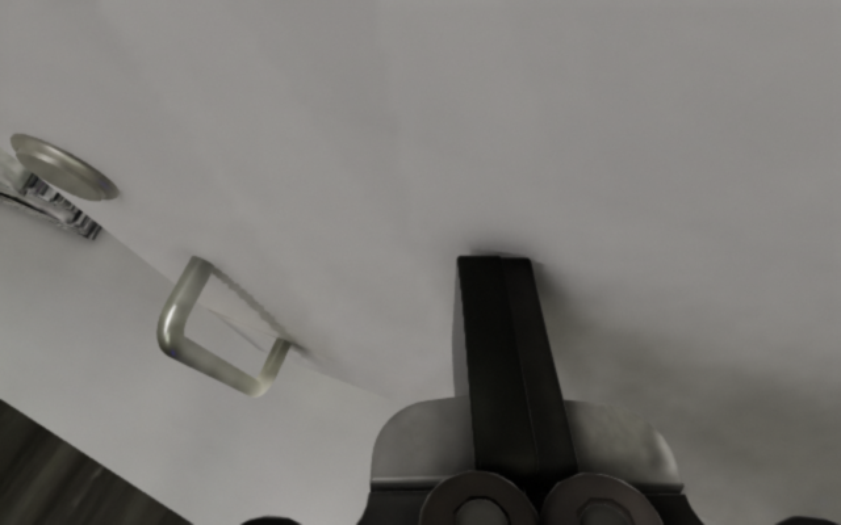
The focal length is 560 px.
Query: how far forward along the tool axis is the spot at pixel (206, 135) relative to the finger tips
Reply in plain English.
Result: The spot at pixel (206, 135) is 0.5 inches ahead.
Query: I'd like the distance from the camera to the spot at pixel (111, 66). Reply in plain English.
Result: Roughly 3.1 inches.
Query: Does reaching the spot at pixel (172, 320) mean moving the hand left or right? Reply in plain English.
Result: Left.
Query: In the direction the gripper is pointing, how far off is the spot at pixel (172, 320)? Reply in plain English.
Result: Roughly 1.8 inches.
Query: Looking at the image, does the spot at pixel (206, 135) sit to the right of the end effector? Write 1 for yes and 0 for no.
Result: 0
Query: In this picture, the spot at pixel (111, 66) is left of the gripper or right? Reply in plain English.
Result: I'm going with left.
